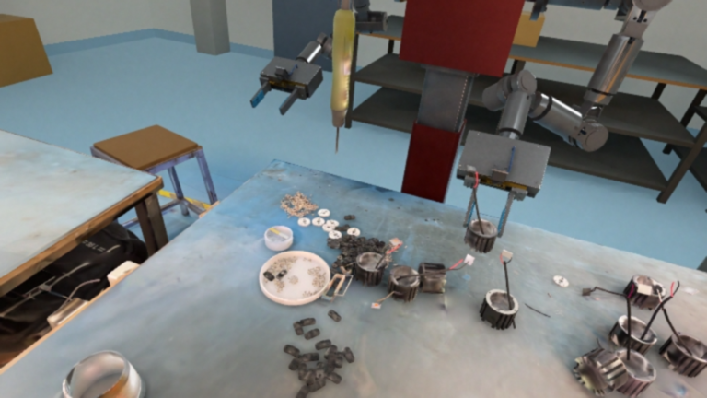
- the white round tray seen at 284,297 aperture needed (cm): 11.8
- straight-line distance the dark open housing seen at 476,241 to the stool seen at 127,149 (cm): 136.8
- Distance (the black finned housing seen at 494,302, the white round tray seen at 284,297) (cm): 34.2
